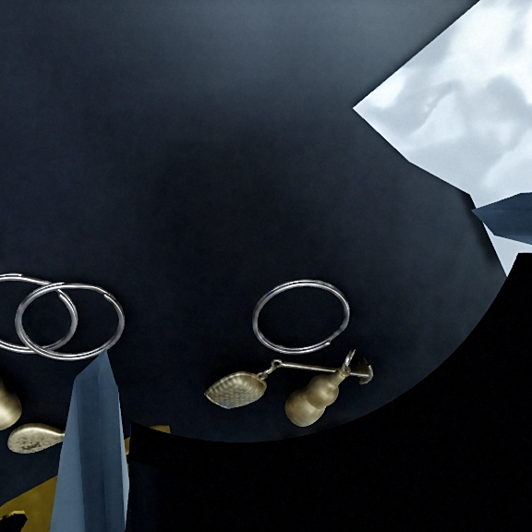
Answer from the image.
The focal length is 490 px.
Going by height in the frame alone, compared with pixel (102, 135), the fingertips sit lower.
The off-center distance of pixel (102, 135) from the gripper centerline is 0.04 m to the left.
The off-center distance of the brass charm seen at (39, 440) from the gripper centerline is 0.07 m to the left.
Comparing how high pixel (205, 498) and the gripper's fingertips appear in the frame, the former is lower.
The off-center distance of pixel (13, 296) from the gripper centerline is 0.07 m to the left.
